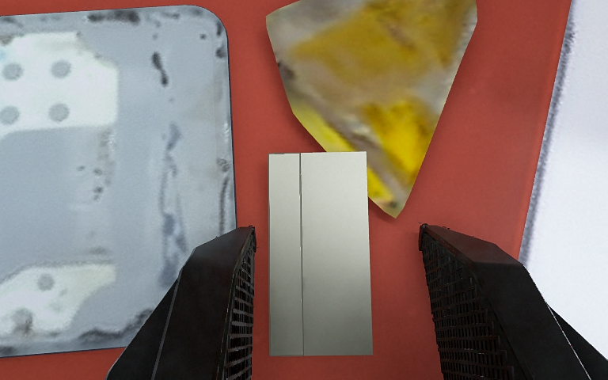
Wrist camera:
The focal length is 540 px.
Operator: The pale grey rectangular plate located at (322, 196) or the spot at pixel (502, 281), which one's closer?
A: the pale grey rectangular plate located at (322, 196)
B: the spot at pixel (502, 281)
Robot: B: the spot at pixel (502, 281)
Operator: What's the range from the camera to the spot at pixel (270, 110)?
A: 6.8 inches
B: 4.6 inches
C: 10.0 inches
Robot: B: 4.6 inches
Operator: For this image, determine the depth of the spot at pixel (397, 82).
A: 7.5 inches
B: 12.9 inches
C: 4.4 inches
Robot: C: 4.4 inches
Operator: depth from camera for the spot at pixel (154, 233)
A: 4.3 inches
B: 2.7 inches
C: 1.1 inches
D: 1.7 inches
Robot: A: 4.3 inches
